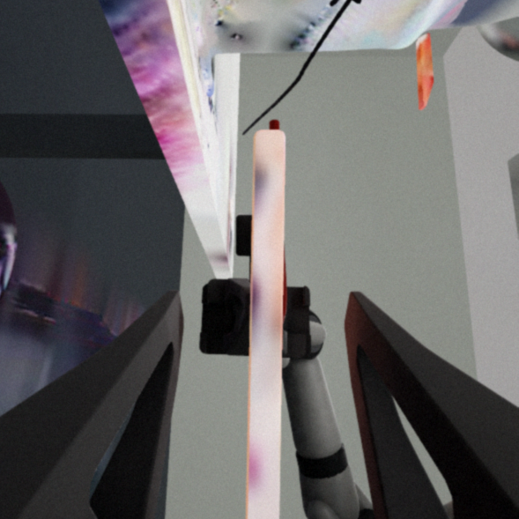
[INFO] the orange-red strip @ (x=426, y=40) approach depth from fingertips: 29.5 centimetres.
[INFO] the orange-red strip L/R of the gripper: Right.
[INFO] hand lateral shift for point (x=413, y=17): 11.7 centimetres right.
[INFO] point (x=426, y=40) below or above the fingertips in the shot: Above.
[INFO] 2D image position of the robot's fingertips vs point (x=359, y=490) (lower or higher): Higher.
